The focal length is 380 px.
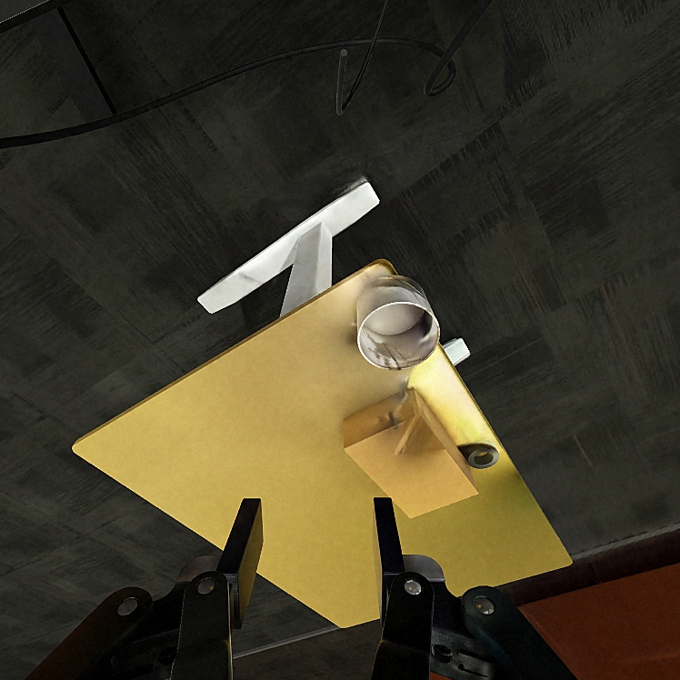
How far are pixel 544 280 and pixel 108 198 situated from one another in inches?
51.44

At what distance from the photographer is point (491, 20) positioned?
0.850m

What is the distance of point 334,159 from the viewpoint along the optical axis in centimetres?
100.3

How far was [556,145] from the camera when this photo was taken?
98.7 centimetres

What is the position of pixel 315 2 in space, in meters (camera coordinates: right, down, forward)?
(-0.053, -0.740, 0.831)

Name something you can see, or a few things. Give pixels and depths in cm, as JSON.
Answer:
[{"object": "open cylindrical container", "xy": [404, 305], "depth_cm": 49.5}, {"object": "brown box", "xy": [395, 423], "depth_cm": 53.5}]

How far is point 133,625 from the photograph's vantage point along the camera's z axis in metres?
0.096

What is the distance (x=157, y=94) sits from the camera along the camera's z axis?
0.921 meters

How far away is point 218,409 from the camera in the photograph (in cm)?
59.8

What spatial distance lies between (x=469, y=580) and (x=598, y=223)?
1.022 meters

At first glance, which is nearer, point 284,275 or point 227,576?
point 227,576

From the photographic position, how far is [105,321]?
1269 millimetres

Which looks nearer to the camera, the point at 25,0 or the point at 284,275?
the point at 25,0

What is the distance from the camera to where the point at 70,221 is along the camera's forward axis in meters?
1.087

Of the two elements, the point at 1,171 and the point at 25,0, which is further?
the point at 1,171

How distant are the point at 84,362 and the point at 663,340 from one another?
80.10 inches

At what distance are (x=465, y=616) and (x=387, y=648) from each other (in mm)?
26

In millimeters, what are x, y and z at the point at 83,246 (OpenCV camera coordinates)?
(-765, -278, 1128)
